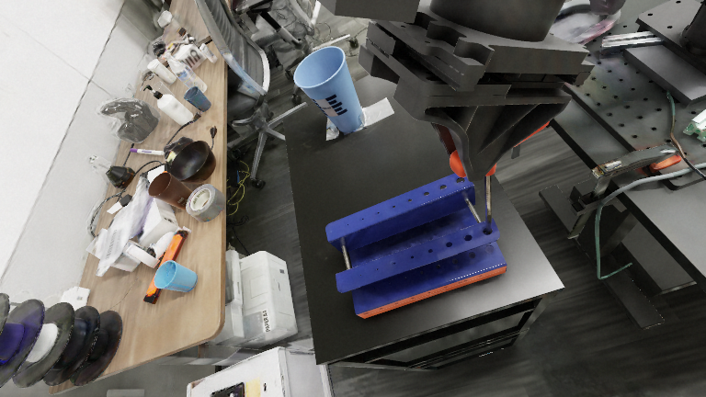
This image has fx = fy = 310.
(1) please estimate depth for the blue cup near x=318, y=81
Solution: Around 550 mm.
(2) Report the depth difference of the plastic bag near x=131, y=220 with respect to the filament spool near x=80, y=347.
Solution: Around 183 mm deeper.
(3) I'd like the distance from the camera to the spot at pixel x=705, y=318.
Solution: The spot at pixel x=705, y=318 sits about 982 mm away.
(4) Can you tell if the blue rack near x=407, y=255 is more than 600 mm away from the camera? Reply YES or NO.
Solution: NO.
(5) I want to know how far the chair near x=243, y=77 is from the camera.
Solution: Approximately 1450 mm.
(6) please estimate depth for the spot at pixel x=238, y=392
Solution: It's 1034 mm away.
